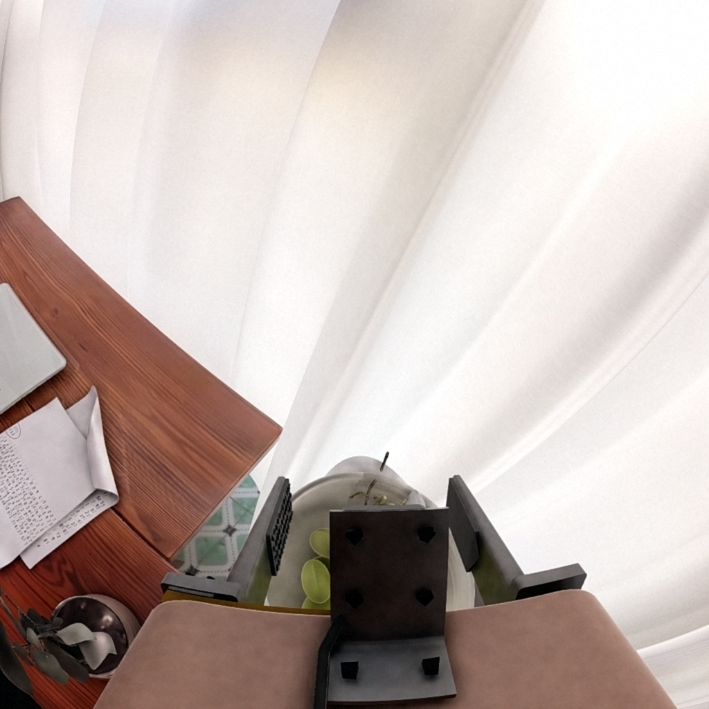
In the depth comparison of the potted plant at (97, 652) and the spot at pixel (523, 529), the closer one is the potted plant at (97, 652).
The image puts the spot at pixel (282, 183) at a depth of 34.8 cm.
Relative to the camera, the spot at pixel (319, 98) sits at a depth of 28.1 cm.
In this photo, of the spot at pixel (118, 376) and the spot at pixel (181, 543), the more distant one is the spot at pixel (118, 376).
